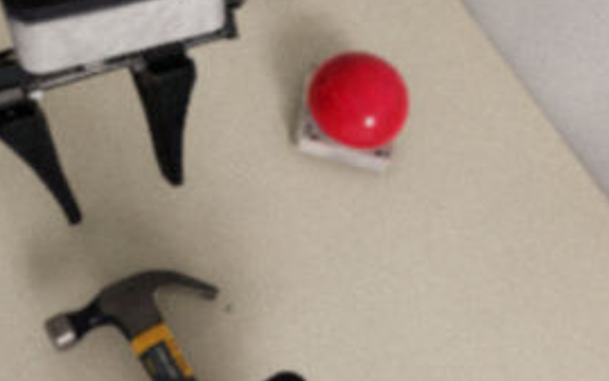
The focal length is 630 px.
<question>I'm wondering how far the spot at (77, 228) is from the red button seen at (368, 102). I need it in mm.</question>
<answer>around 246 mm</answer>
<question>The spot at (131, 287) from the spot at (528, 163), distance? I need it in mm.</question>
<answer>around 389 mm</answer>
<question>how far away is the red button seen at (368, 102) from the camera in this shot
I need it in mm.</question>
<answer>around 505 mm</answer>
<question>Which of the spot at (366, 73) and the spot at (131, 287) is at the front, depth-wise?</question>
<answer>the spot at (131, 287)</answer>
